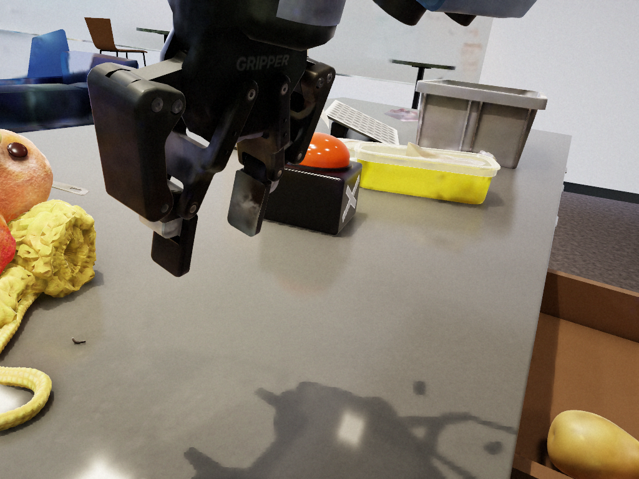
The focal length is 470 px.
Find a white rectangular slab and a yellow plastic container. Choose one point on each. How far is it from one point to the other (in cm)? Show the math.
White rectangular slab: at (365, 124), depth ≈ 122.9 cm
Yellow plastic container: at (469, 188), depth ≈ 78.5 cm
Gap across the image ≈ 25.0 cm
Depth gap = 122.9 - 78.5 = 44.4 cm
Distance = sqrt(gap across the image^2 + depth gap^2) = sqrt(25.0^2 + 44.4^2) = 51.0 cm
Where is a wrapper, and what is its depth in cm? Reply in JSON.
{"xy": [397, 115], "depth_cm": 174.3}
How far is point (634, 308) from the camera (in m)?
0.679
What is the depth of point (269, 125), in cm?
23.7
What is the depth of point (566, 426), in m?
0.443
